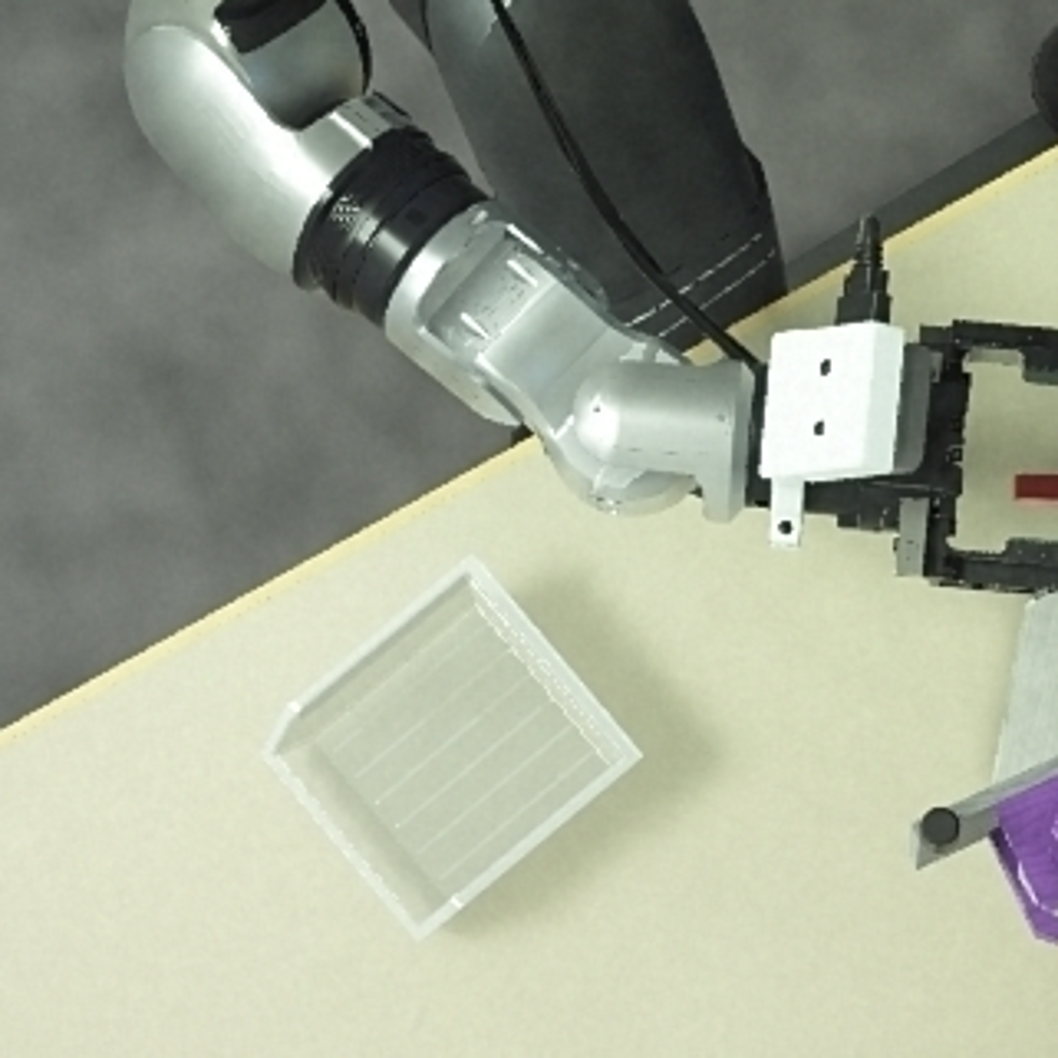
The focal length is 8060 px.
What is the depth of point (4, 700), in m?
3.640
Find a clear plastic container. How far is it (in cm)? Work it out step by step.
Pixel: (440, 710)
Opposite edges: (333, 840), (556, 654)
Size in pixels = √((556 − 333)² + (840 − 654)²) = 290 px
Actual size ≈ 10.4 cm
Distance = focal length × actual size ÷ size in pixels = 8060 × 10.4 ÷ 290 = 289.0 cm
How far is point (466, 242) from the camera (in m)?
2.698
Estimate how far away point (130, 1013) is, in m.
2.830
